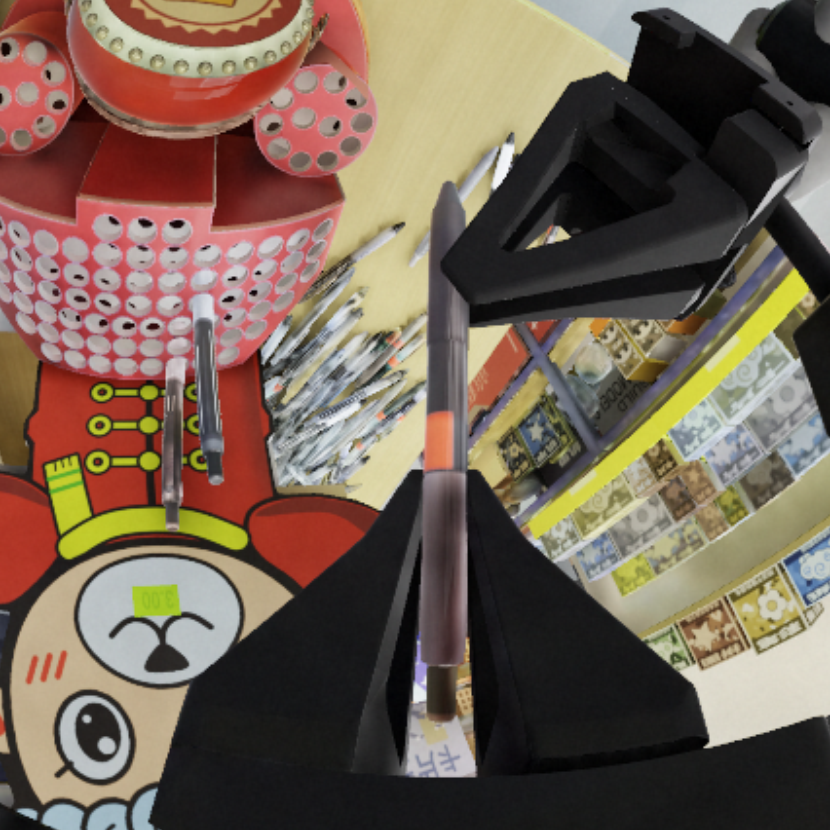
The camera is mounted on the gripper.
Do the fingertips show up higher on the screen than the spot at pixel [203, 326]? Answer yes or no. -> No.
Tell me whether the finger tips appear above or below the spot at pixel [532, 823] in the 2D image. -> Above.
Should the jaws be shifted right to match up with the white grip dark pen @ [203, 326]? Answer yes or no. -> No.
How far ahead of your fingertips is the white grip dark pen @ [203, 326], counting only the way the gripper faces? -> 11.9 cm.
